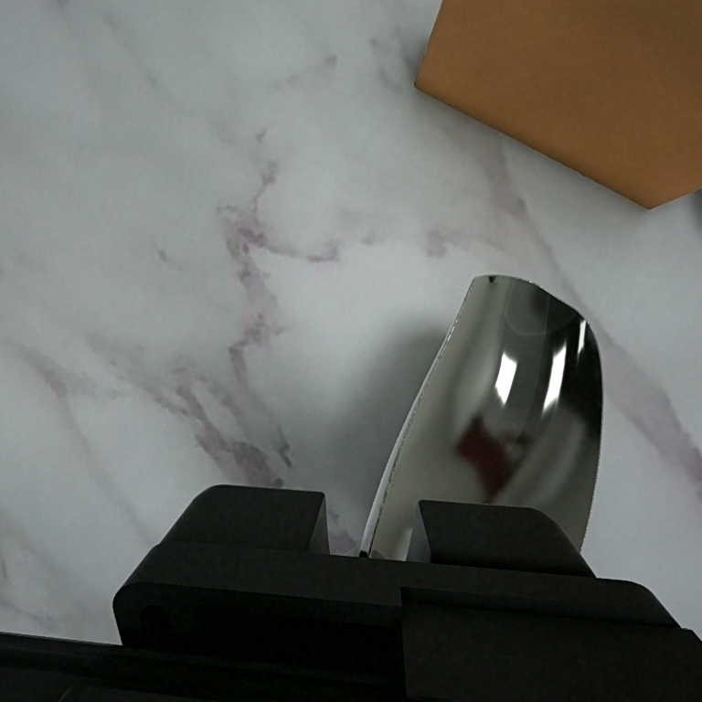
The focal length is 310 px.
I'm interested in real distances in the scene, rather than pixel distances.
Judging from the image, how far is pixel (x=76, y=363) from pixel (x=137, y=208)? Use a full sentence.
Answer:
Pixel (x=76, y=363) and pixel (x=137, y=208) are 94 mm apart.
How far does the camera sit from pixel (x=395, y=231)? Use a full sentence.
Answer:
Seen from the camera, pixel (x=395, y=231) lies at a depth of 188 mm.
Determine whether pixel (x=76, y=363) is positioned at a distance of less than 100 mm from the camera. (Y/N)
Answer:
N
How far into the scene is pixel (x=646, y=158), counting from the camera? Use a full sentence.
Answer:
In camera coordinates, pixel (x=646, y=158) has a depth of 171 mm.
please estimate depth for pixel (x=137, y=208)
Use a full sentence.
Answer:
As far as I can tell, pixel (x=137, y=208) is 175 mm from the camera.
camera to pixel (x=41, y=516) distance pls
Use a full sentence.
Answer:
The distance between the lens and pixel (x=41, y=516) is 175 mm.
